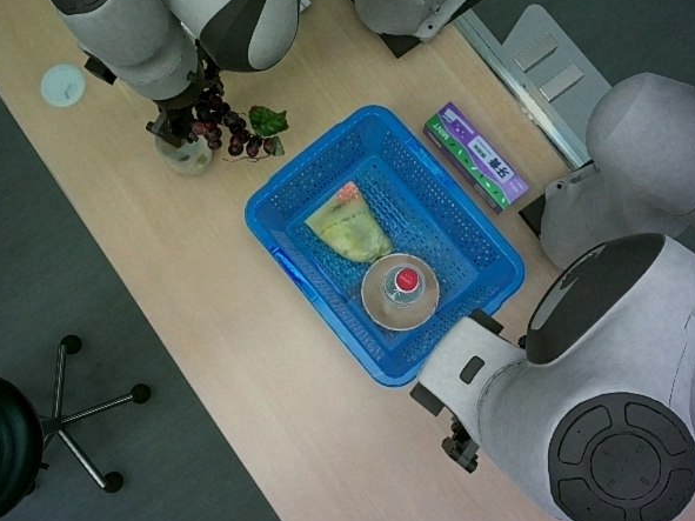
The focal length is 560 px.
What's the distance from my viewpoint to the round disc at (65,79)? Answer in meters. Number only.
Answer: 0.965
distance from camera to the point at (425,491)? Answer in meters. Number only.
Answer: 0.855
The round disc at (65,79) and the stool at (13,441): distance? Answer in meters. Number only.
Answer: 0.742
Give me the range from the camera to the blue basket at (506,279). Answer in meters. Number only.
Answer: 0.809
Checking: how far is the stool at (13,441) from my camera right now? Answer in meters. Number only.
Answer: 1.155
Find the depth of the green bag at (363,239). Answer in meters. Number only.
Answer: 0.889
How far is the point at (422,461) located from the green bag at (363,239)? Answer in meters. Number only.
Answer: 0.358
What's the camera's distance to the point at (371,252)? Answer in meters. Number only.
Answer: 0.886
